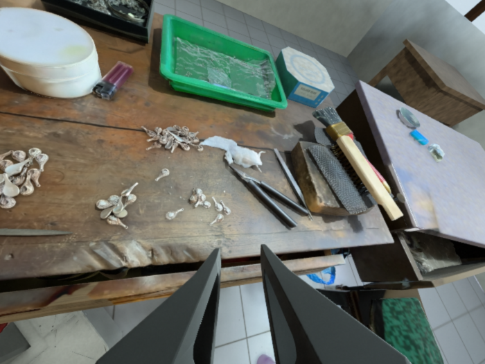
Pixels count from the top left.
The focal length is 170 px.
**Measure how far the wooden handled brush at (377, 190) is from the gripper's fingertips. In centimetres, please.**
Roughly 28.4 cm.

**What left-right shift would put the TCP in line with the black box at (141, 28)? In centimetres, please.**
My estimate is 16.4 cm left.

**Forward gap along the approach axis between gripper tips and the purple lighter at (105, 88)? In centimetres, please.**
20.1 cm from the fingertips.

**From the fingertips, how far forward (along the gripper axis) is the brown block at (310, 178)? In centimetres, please.**
The brown block: 18.5 cm.

**The metal file on the left side of the tool?**
Yep.

**Along the hand's own axes, what displacement gets it to the green plastic container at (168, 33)? In centimetres, please.**
12.3 cm left, 20.5 cm up and 32.0 cm forward to reach the green plastic container.

**Sideways and up-down adjustment to point the claw at the purple lighter? In centimetres, please.**
It needs 18.6 cm left and 11.1 cm up.

**What distance along the pointing axis separates the jaws from the black box at (141, 28)? In centimetres, please.**
Roughly 30.7 cm ahead of the tips.

